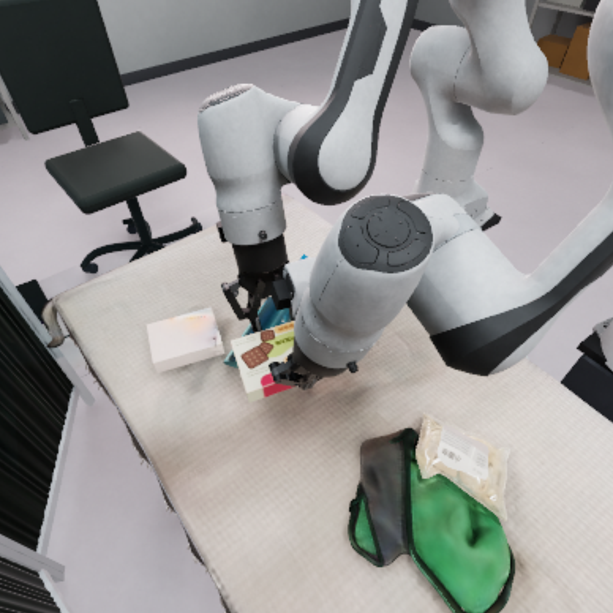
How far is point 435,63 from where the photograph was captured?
772mm

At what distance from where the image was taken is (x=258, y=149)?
0.505 m

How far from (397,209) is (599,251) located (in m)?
0.147

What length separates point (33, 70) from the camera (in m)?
1.594

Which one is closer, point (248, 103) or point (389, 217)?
point (389, 217)

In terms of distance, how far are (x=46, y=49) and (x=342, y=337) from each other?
1.828 metres

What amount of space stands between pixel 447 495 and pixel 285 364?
0.973 ft

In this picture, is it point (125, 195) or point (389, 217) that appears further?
point (125, 195)

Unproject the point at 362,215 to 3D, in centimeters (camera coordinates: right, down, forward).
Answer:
(4.2, -6.6, 31.7)

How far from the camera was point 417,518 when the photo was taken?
0.548 meters

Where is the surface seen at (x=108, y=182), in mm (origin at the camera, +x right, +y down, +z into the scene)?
(-754, -462, 1625)

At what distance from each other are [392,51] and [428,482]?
538mm

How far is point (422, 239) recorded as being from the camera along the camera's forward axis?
0.312m

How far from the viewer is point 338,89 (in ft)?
1.446

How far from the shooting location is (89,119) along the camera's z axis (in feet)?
5.891

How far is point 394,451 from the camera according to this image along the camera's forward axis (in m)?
0.627

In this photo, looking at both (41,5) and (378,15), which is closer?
(378,15)

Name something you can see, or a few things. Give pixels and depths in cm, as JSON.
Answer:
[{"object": "white box", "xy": [174, 349], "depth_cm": 73.4}, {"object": "office chair", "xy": [32, 48], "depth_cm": 155.7}]
